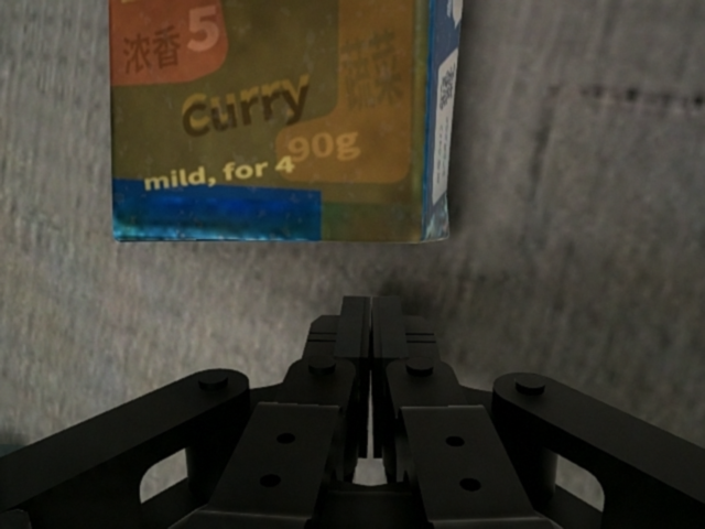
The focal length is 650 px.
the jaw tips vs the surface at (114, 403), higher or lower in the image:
higher
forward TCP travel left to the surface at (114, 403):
42 millimetres
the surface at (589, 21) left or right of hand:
right
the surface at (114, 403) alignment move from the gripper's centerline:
left by 83 millimetres / down by 41 millimetres
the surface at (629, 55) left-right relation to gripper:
right
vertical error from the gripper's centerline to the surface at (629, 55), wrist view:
up by 65 millimetres
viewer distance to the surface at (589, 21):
143 millimetres
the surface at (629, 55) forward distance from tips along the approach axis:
9 millimetres
